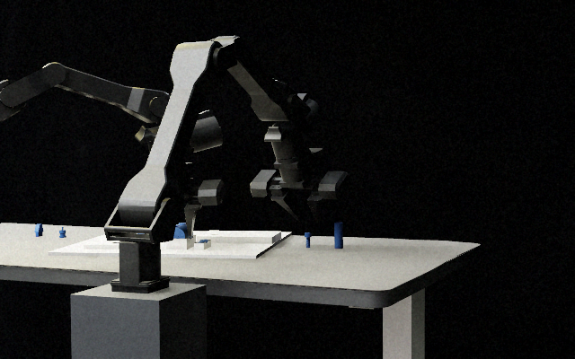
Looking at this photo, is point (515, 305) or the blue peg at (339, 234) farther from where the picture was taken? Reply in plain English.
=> Probably point (515, 305).
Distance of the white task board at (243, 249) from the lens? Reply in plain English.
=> I'd say 1.78 meters.
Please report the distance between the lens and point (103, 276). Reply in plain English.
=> 1.57 meters, roughly.
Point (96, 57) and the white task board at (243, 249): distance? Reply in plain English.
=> Somewhere around 1.11 meters.
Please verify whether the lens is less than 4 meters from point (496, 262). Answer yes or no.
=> Yes.
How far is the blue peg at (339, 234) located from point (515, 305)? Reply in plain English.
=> Estimated: 0.62 meters.
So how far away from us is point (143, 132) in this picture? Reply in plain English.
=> The depth is 1.72 meters.
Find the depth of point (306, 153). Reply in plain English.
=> Roughly 1.79 meters.
